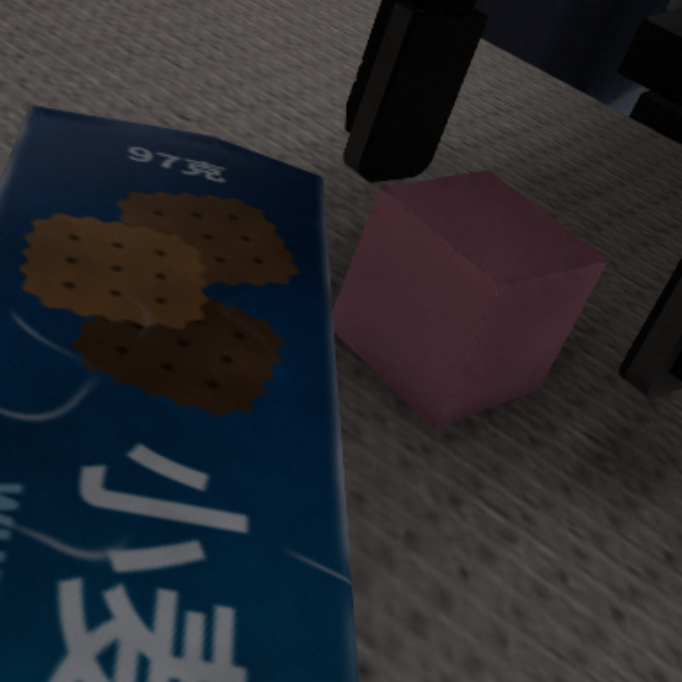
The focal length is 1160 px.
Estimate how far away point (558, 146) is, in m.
0.373
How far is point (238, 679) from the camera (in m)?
0.114
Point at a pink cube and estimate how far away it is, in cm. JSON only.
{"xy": [508, 283], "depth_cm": 21.5}
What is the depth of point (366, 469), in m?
0.214
